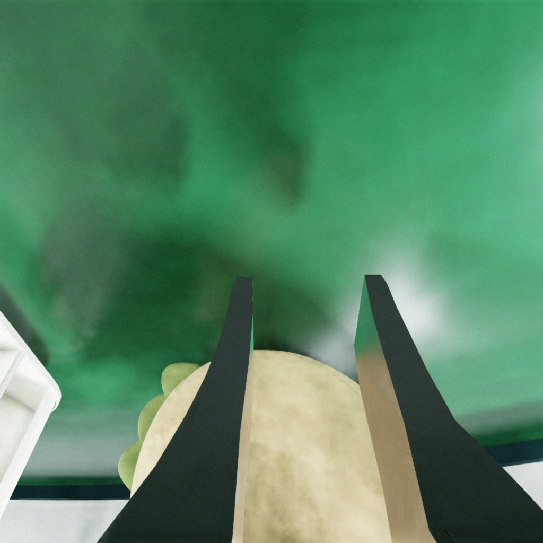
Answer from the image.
Taking the spot at pixel (506,138) as the reference, how far behind it is the spot at pixel (294,325) in depth in centimetres? Tell me briefly. Roughly 5.2cm farther from the camera.
I'd like the distance from the camera to the spot at pixel (283,20). Report lengths in centimetres. Tell me briefly. The spot at pixel (283,20) sits about 9.9cm away.
Which of these is closer to the viewer: the spot at pixel (419,419) or the spot at pixel (344,138)? Tell me briefly. The spot at pixel (419,419) is the nearer one.
Say the depth of the spot at pixel (513,50). Report lengths in centimetres. Tell me briefly. I'd say 9.7cm.
